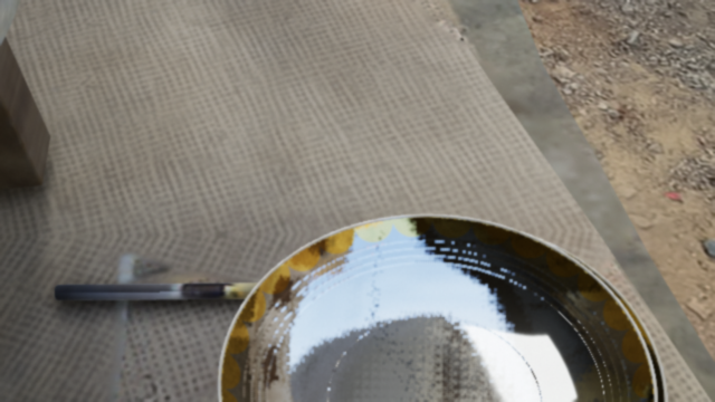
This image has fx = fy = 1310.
The distance from the camera to the spot at pixel (440, 401) is 64.0 centimetres.
By my estimate, the spot at pixel (540, 295) is 67.3 centimetres from the camera.
Relative to the camera, the spot at pixel (396, 218) sits at a depth of 69.1 centimetres.
